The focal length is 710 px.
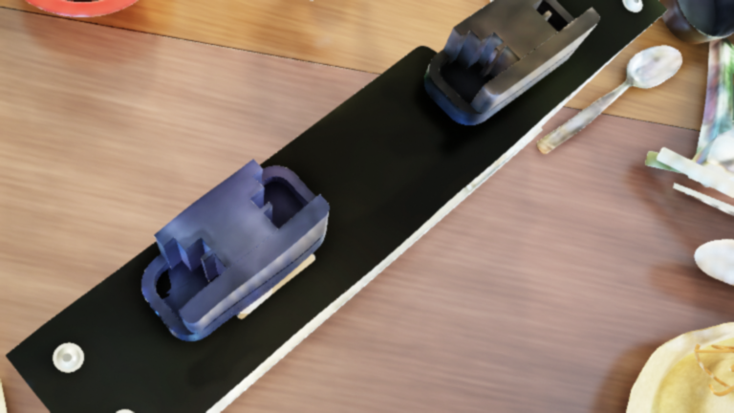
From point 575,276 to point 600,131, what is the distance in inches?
6.32

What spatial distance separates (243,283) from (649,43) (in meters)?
0.634

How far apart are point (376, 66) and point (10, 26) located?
34.0 centimetres

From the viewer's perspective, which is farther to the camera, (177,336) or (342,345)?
(342,345)

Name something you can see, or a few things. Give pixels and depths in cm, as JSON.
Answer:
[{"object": "silver spoon", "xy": [649, 71], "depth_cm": 77.4}, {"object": "black holder", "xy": [534, 30], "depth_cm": 38.3}, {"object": "stand", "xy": [668, 163], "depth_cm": 70.1}]

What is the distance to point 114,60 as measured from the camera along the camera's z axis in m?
0.660

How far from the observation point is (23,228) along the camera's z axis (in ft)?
1.970

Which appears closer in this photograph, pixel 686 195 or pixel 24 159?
pixel 24 159

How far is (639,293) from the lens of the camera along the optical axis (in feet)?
2.280

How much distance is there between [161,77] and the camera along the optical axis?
664mm

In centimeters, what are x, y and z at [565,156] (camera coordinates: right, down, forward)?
(20.1, -5.1, 72.4)

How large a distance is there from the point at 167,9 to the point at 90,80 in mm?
103

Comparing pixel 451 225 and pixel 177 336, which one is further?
pixel 451 225

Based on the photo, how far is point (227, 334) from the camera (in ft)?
1.136

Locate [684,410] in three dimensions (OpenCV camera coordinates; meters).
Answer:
(0.287, 0.184, 0.646)

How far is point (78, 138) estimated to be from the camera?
0.632 metres

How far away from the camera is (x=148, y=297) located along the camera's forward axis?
33.5cm

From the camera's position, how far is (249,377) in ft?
1.837
